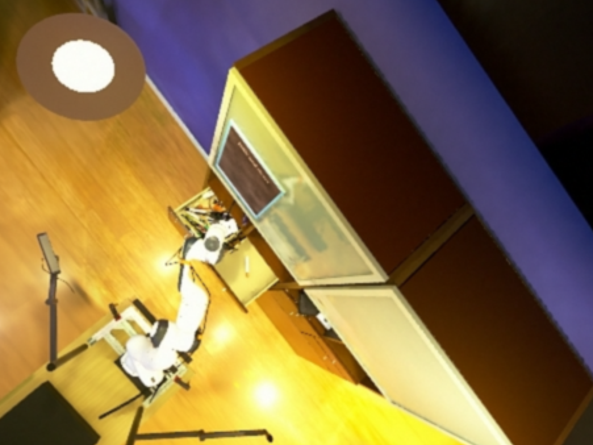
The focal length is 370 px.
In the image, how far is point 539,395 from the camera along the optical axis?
3.576 ft

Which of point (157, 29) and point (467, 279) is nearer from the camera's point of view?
point (467, 279)

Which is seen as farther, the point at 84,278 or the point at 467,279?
the point at 84,278

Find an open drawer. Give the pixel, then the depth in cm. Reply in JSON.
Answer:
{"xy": [197, 196], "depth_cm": 201.5}

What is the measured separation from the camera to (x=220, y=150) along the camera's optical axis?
1.41 metres

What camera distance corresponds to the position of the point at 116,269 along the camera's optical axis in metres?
2.76

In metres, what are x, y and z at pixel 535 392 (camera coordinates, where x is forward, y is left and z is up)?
(1.087, -0.716, -0.511)

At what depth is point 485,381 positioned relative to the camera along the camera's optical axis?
104.1 cm

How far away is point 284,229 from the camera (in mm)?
1411

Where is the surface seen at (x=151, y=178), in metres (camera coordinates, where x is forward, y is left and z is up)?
(2.963, 1.167, 0.352)

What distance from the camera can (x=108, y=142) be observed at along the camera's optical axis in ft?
9.55

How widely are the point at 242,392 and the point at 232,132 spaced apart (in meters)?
2.37

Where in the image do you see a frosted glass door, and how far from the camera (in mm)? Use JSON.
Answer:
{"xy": [299, 199], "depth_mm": 1136}

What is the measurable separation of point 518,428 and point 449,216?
643mm

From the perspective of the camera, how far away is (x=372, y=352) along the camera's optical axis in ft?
4.86

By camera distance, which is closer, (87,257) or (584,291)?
(584,291)

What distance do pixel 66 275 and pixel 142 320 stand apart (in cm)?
99.6

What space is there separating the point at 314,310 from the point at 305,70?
4.366ft

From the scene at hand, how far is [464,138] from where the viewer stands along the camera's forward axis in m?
1.03
